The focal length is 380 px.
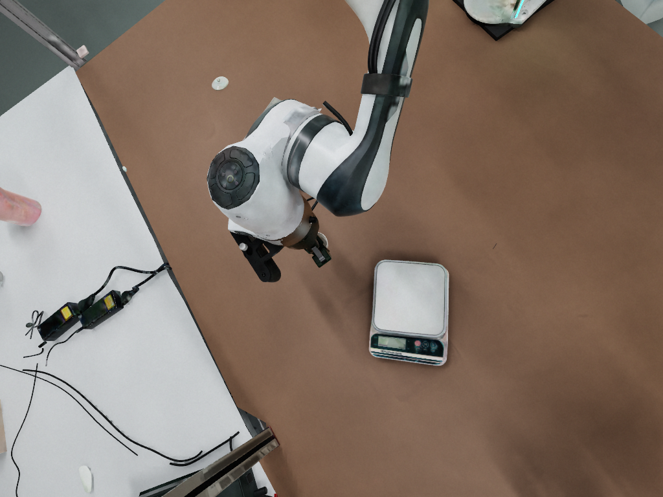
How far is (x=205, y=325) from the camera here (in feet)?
2.845

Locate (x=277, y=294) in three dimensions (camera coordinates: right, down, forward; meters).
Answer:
(-0.122, 0.103, 0.848)

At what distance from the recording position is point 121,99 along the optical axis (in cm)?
107.8

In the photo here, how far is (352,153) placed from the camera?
417mm

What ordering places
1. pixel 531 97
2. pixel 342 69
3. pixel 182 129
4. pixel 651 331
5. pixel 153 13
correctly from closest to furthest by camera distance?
pixel 651 331 → pixel 531 97 → pixel 342 69 → pixel 182 129 → pixel 153 13

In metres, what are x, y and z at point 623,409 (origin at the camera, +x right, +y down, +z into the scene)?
(0.516, 0.286, 0.666)

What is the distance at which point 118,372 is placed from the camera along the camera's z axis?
890 millimetres

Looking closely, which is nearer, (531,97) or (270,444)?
(270,444)

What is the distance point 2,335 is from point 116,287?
347mm

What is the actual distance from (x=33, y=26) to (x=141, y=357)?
36.88 inches

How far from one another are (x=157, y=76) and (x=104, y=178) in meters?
0.326

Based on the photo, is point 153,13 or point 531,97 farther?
point 153,13

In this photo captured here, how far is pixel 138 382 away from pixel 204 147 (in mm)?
597

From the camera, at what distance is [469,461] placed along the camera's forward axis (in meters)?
0.697

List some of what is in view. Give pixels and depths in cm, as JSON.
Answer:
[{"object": "digital balance", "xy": [402, 306], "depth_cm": 74.8}]

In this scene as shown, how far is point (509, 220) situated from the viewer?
30.68 inches

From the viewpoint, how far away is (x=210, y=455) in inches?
31.57

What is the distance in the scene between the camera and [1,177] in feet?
3.649
